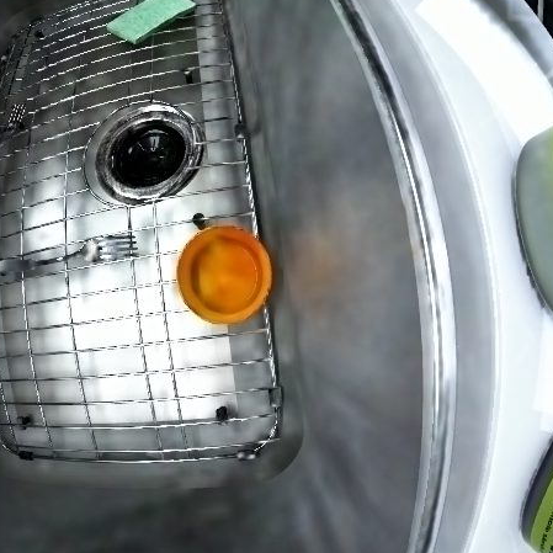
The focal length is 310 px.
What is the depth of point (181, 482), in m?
0.27
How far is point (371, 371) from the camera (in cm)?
12.4
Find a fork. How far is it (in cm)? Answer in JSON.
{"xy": [91, 253], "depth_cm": 27.5}
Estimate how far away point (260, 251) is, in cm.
25.3
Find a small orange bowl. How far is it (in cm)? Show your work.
Pixel: (238, 265)
Edges: (224, 225), (224, 325)
Size in pixels = 325 - 225 = 100 px
True size ≈ 8.0 cm
Depth = focal length · true size / size in pixels = 310 · 8.0 / 100 = 24.8 cm
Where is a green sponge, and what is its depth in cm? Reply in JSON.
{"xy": [144, 22], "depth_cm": 26.9}
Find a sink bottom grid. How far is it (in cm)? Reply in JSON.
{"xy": [276, 398], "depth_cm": 27.3}
